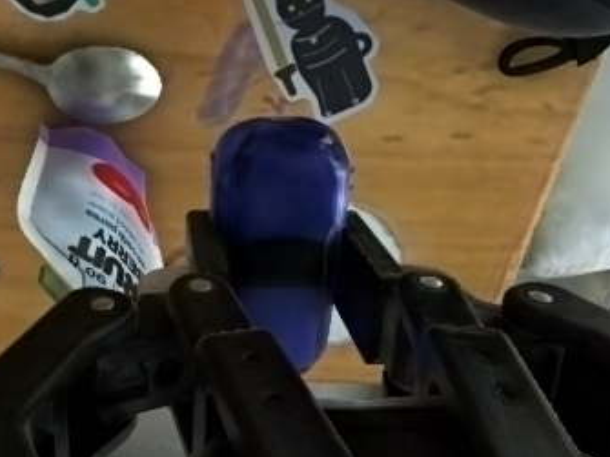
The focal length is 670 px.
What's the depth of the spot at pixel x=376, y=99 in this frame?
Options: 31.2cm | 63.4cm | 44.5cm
31.2cm
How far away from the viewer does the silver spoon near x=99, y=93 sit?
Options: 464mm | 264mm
264mm
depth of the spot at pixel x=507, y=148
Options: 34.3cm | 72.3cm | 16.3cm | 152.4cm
34.3cm
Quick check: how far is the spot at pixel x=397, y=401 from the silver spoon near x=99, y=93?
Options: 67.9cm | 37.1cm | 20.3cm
20.3cm
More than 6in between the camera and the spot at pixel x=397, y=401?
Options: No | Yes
No
